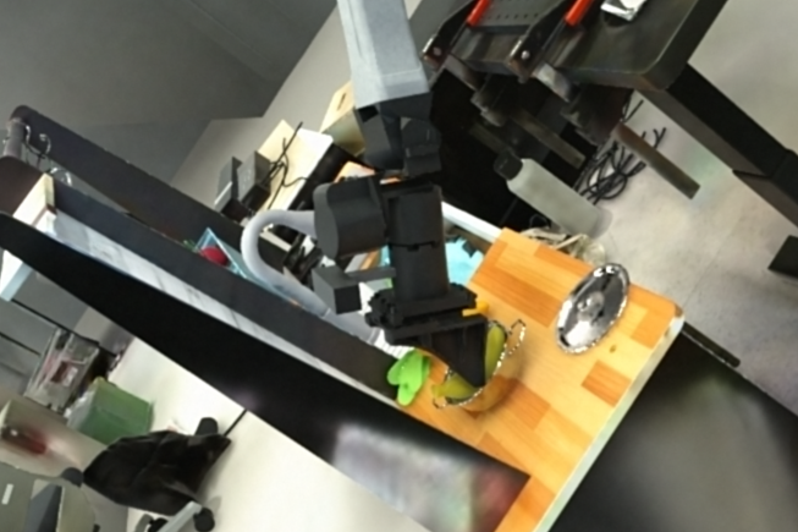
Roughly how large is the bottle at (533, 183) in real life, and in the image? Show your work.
Real size ≈ 26.1 cm
Endpoints: (497, 157), (594, 228)
Apparent size = √((594 − 497)² + (228 − 157)²) = 120 px
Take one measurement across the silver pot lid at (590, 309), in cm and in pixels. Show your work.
Real size ≈ 9.8 cm
Endpoints: (564, 350), (620, 265)
Apparent size = √((620 − 564)² + (350 − 265)²) = 102 px
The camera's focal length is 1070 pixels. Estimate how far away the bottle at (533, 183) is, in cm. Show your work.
Distance = focal length × real size / apparent size = 1070 × 26.1 / 120 = 232.7 cm
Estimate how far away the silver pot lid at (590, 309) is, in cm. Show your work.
Distance = focal length × real size / apparent size = 1070 × 9.8 / 102 = 102.8 cm
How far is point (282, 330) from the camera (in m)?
1.212
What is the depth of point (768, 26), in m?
2.151
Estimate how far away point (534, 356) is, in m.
1.076
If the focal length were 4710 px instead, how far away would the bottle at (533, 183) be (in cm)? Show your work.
Distance = focal length × real size / apparent size = 4710 × 26.1 / 120 = 1024.4 cm
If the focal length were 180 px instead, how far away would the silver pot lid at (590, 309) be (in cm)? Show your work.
Distance = focal length × real size / apparent size = 180 × 9.8 / 102 = 17.3 cm
